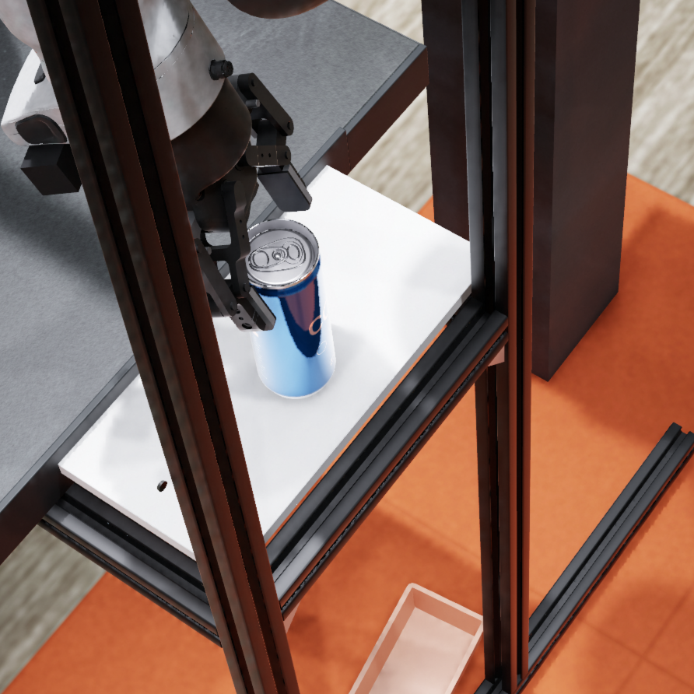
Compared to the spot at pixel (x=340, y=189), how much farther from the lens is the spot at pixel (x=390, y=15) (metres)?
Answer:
1.01 m
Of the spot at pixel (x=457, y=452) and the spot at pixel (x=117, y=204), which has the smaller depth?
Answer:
the spot at pixel (x=117, y=204)
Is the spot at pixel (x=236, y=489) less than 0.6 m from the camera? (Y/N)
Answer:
N
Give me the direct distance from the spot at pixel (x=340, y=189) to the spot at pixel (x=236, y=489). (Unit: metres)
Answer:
0.36 m
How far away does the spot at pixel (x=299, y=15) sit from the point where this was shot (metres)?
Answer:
1.47 m
